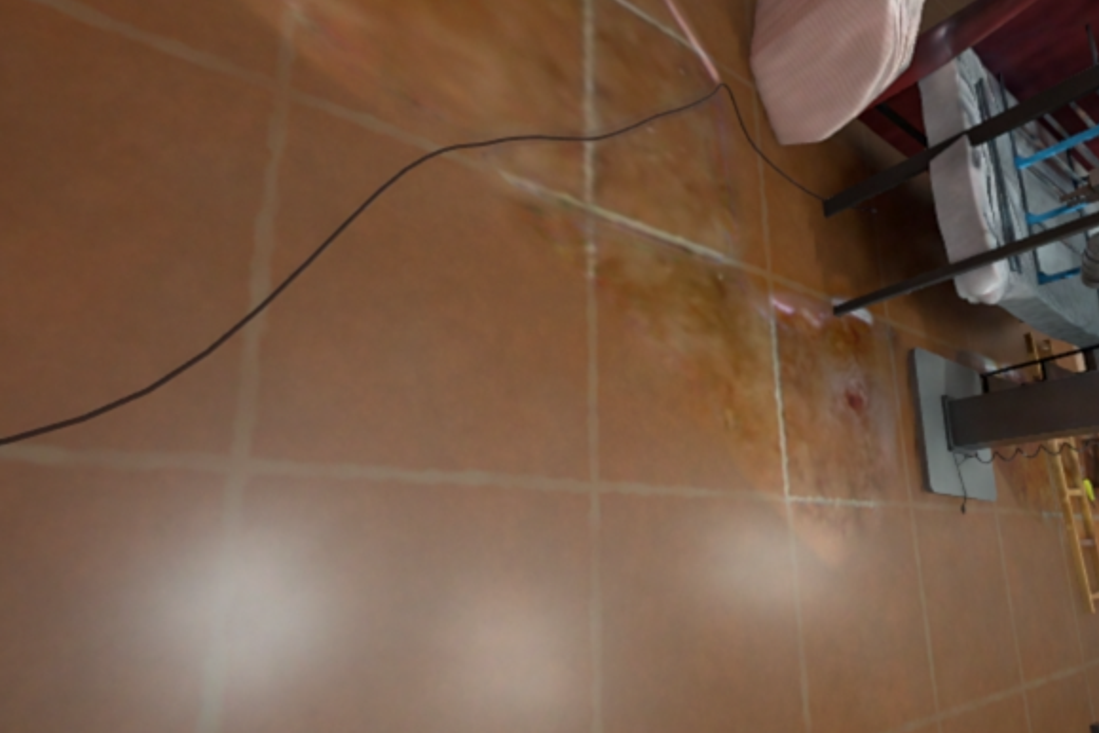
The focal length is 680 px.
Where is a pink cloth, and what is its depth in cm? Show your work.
Pixel: (800, 35)
Opposite edges: (751, 39), (914, 39)
Size in pixels = 914 - 751 = 163 px
Actual size ~ 47.3 cm
Distance from the camera = focal length * actual size / size in pixels = 680 * 47.3 / 163 = 197.3 cm
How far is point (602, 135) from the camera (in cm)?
153.8
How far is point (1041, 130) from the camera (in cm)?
231.0
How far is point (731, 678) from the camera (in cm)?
145.9
